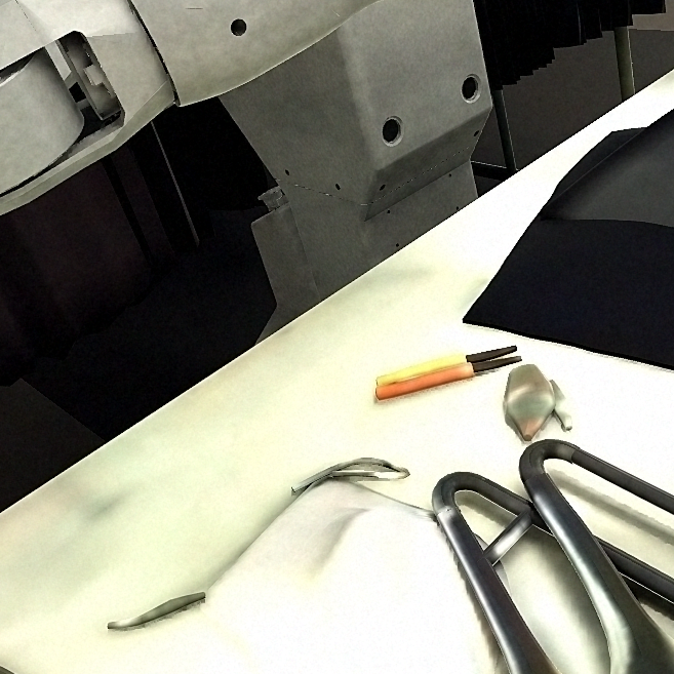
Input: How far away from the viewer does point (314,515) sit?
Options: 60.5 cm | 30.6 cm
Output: 60.5 cm
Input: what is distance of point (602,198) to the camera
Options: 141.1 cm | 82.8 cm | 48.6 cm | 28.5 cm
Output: 82.8 cm
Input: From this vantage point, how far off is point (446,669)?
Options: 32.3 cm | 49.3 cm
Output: 49.3 cm
